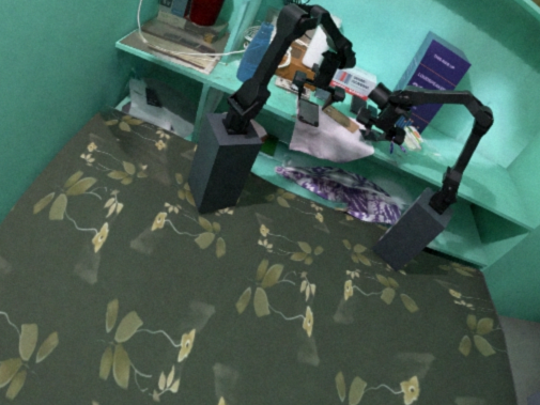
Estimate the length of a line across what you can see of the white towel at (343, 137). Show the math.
Physical size ≈ 30.6 cm
Edge pixels: (295, 122), (373, 146)
Apparent size = √((373 - 295)² + (146 - 122)²) = 82 px
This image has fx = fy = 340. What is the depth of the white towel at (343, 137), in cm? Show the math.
Distance = focal length × physical size / apparent size = 340 × 30.6 / 82 = 126.9 cm
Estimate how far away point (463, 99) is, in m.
0.945
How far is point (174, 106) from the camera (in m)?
1.423
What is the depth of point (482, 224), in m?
1.795
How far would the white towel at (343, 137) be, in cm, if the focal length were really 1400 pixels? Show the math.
Distance = focal length × physical size / apparent size = 1400 × 30.6 / 82 = 522.4 cm
